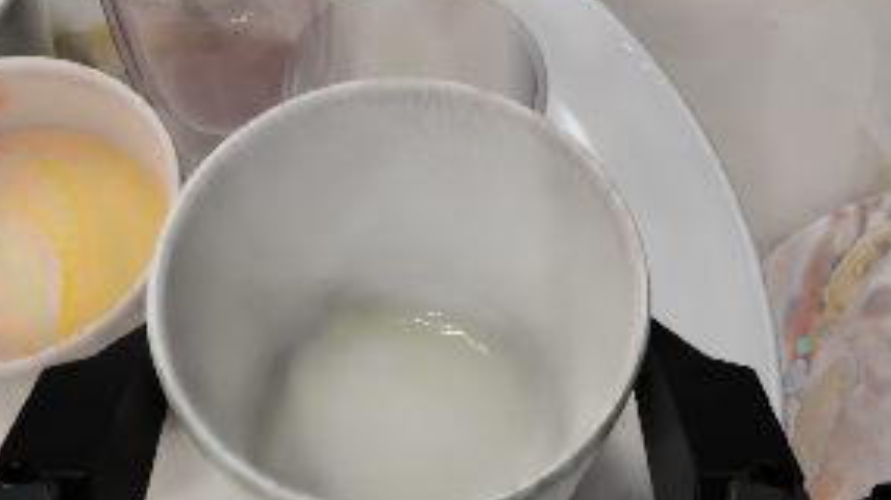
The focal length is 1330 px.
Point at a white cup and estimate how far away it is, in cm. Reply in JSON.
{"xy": [448, 345], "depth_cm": 25.3}
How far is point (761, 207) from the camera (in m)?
0.486
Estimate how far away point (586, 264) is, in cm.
21.3
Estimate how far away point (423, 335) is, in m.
0.254
